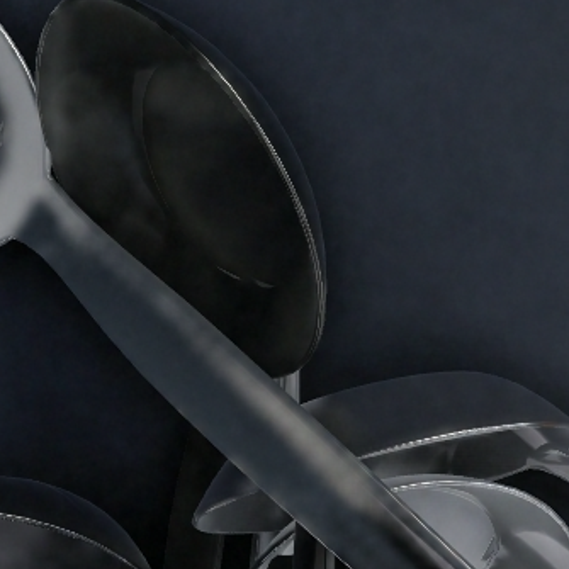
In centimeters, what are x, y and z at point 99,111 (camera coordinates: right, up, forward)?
(-2.5, 2.3, 9.9)

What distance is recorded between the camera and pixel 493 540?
0.431ft

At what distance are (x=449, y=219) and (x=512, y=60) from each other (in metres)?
0.03

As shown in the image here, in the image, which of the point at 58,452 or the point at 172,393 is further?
the point at 58,452

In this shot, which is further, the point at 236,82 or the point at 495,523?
the point at 495,523

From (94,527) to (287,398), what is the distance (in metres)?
0.04

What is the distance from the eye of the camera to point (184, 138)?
3.90 inches

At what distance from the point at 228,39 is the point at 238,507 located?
6.8cm

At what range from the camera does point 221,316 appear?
117mm

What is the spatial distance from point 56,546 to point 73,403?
2.3 cm

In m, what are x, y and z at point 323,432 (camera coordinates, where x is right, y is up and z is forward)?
(0.004, -0.016, 0.082)

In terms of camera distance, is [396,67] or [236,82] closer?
[236,82]

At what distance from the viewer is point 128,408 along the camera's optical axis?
0.12 m

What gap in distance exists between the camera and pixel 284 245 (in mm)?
103

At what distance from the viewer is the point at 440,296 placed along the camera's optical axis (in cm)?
12.0

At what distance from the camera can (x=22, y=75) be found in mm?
97

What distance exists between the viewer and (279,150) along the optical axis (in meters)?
0.08

